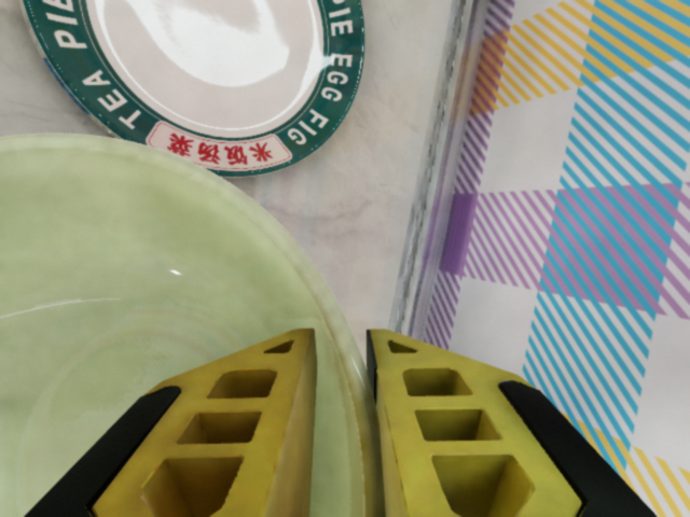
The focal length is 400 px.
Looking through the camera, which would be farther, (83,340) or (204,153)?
(204,153)

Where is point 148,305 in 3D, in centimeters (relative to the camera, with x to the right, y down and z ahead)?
(-6.9, 1.6, 14.0)

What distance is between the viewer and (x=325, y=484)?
0.108 meters

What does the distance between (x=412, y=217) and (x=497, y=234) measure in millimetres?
88

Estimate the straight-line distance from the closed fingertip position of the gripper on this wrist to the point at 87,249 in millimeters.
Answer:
92

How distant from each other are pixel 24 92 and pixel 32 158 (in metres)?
0.184

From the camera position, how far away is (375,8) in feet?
1.064

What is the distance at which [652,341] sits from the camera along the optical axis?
262mm

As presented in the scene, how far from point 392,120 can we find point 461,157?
136 mm

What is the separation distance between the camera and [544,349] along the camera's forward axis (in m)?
0.326

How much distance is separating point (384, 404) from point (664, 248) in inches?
11.38

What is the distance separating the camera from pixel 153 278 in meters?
0.137

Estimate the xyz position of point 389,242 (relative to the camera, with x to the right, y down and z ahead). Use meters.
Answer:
(0.040, -0.014, 0.354)

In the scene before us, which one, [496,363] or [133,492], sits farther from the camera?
[496,363]

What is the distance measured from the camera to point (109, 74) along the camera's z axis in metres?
0.232

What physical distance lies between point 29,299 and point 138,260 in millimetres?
38

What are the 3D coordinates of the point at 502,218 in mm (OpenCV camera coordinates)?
(151, -39, 384)

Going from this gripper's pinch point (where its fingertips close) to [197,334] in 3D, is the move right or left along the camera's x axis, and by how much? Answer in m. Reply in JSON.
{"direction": "left", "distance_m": 0.051}

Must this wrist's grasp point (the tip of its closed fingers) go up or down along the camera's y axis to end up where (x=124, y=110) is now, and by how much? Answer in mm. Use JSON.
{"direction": "up", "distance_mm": 108}

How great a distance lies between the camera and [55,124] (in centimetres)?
23.7

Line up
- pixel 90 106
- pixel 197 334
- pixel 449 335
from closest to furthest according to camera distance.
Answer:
1. pixel 197 334
2. pixel 90 106
3. pixel 449 335

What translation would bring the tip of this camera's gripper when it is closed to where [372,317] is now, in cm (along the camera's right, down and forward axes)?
(2.4, 3.0, 25.4)

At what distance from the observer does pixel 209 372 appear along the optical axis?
7.4 cm

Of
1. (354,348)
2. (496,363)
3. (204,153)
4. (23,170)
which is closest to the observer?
(354,348)

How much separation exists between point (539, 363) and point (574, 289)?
0.067m

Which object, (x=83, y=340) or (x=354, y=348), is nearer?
(x=354, y=348)

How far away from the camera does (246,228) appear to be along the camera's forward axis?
9.7 cm
